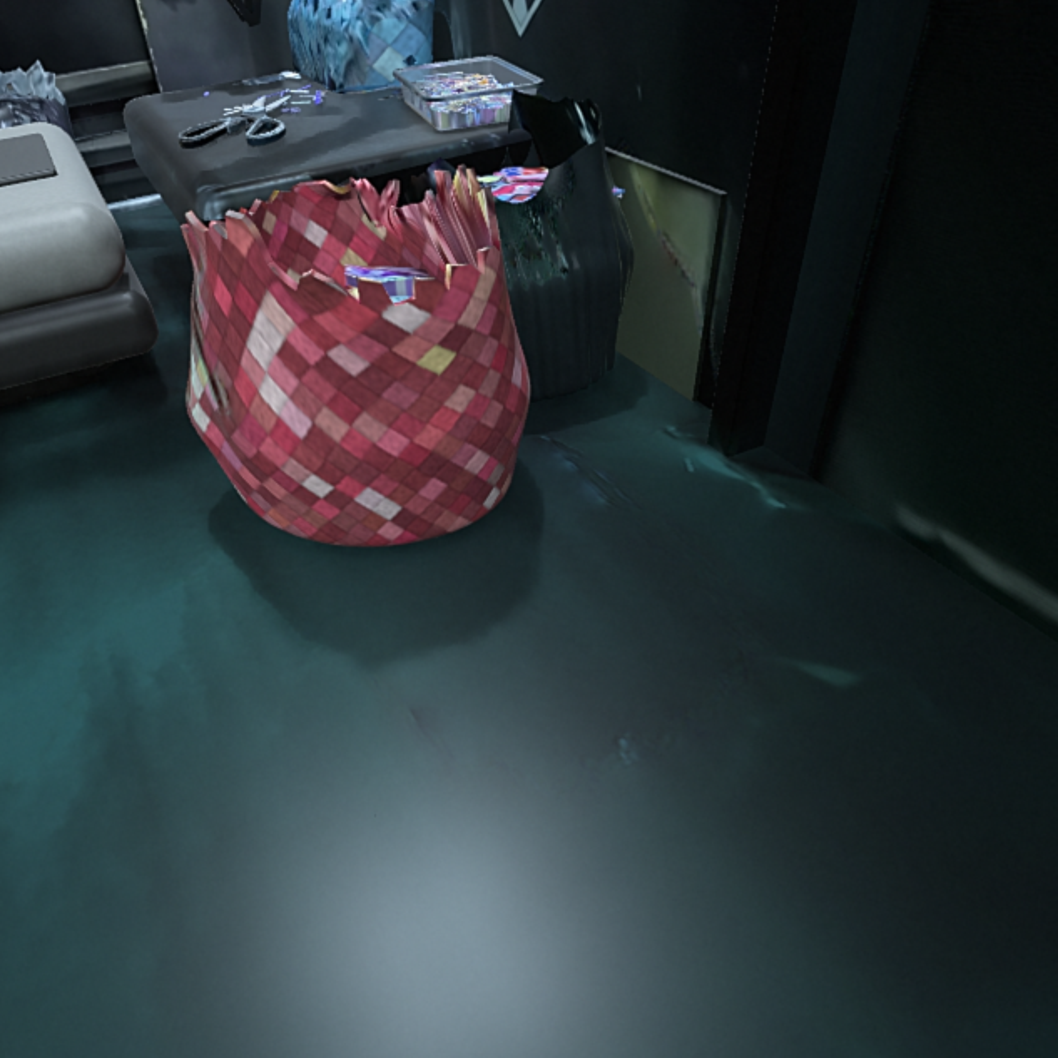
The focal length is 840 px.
the red woven basket physical width - 0.254 m
depth reading for the red woven basket - 0.597 m
d(the clear plastic tub at pixel [462, 116], the red woven basket at pixel [328, 450]) - 0.466 m
